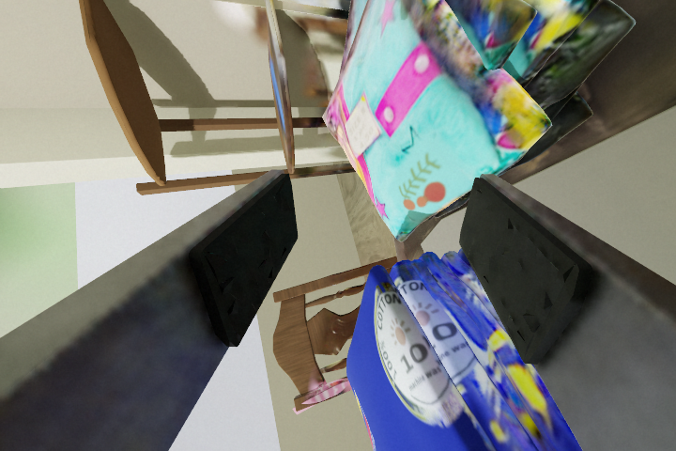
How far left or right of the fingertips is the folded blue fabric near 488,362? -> 72 mm right.
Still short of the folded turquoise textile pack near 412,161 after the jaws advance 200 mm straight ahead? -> No.
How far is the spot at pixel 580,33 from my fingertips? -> Around 160 mm.
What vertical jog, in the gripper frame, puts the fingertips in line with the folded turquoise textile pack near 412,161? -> 15 mm down.
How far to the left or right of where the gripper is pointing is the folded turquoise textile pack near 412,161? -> 29 mm right.
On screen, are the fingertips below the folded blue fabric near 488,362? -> No.
